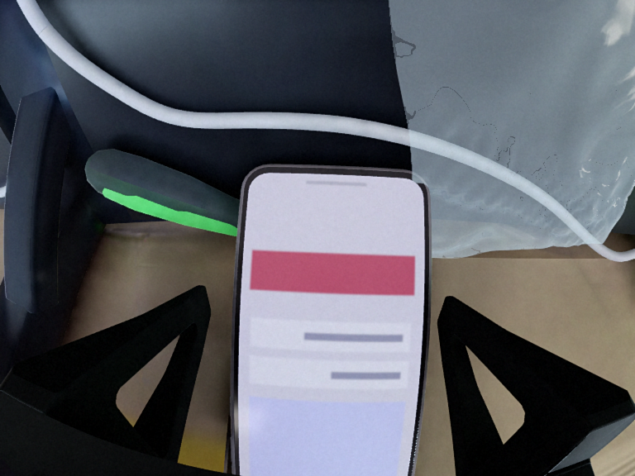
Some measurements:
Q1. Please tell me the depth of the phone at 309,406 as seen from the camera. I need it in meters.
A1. 0.109

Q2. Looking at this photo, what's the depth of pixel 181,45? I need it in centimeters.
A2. 8.7

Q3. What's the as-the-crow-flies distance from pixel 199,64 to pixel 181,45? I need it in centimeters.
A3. 0.9

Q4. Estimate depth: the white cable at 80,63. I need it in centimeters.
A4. 8.0

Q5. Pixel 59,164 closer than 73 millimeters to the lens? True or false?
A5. false

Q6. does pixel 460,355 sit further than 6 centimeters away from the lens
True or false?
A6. true

